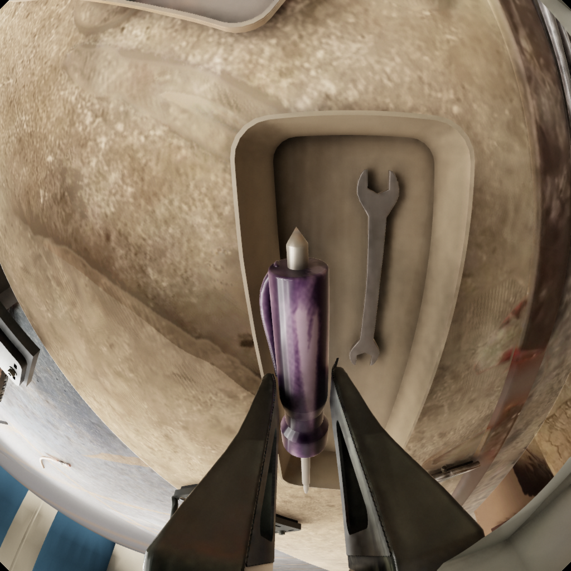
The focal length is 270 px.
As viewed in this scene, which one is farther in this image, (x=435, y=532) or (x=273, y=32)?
(x=273, y=32)

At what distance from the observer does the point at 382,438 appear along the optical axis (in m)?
0.058

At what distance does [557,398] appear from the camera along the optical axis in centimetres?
18.2

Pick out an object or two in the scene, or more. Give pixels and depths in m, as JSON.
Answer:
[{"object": "purple handled small screwdriver", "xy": [294, 332], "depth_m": 0.075}]

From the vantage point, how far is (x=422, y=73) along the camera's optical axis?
8.8 centimetres

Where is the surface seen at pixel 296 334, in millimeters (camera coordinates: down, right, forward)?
(13, 3, 75)

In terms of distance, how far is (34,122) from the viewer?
0.325 ft

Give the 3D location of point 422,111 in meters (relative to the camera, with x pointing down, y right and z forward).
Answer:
(-0.079, 0.063, 0.097)

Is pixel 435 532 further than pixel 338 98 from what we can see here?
No

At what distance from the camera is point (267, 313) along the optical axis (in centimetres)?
8.2

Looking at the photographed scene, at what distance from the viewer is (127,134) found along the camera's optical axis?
0.107 m

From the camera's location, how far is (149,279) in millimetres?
142

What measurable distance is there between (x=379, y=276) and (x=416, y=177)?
47 mm

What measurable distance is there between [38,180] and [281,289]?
18.0 cm

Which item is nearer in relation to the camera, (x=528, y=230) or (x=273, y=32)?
(x=273, y=32)

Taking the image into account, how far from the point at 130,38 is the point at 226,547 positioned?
0.631 ft

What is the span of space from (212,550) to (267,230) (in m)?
0.107

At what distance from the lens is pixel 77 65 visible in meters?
0.086
